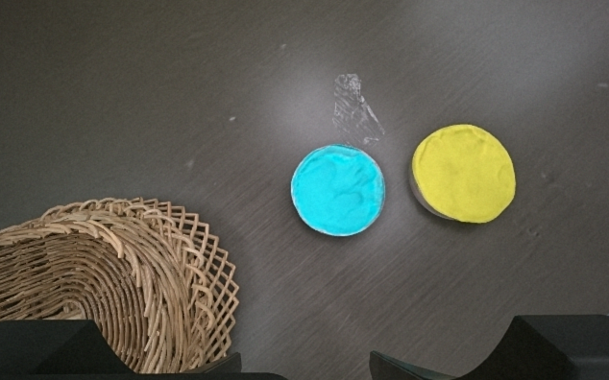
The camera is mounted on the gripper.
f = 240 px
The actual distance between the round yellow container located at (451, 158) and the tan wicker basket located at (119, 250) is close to 28 centimetres.
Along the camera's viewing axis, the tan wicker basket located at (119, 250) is 17 centimetres out.
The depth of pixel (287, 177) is 25 centimetres.
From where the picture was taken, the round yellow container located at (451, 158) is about 23 centimetres away.
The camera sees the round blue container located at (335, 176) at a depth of 23 centimetres.
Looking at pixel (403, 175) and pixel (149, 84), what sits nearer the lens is pixel (403, 175).
